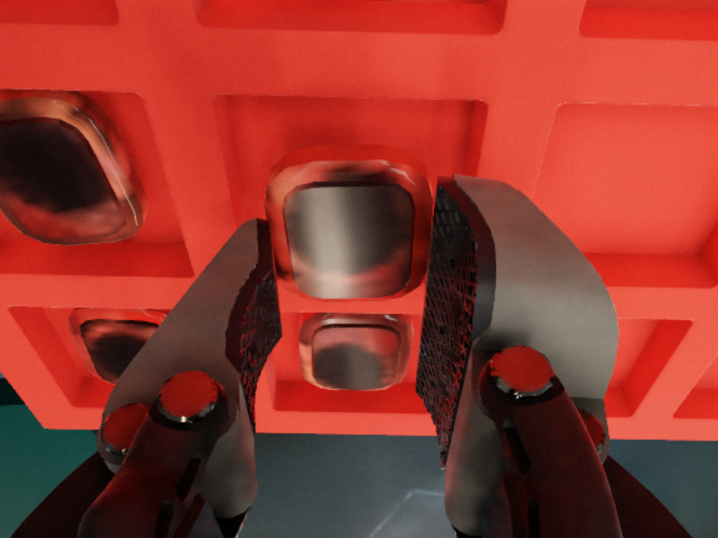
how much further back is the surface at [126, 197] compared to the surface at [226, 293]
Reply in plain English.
The surface at [126, 197] is 3.1 cm farther back.
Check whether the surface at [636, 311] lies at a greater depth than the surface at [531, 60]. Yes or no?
Yes
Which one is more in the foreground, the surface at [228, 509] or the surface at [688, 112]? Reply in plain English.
Pretty sure it's the surface at [228, 509].
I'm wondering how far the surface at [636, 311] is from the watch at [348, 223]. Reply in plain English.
My estimate is 8.7 cm.
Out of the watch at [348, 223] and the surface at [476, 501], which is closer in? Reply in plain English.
Should be the surface at [476, 501].
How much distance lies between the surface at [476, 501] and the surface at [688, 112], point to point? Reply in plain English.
The distance is about 9.2 cm.
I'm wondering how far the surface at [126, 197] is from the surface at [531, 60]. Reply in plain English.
Just about 8.9 cm.
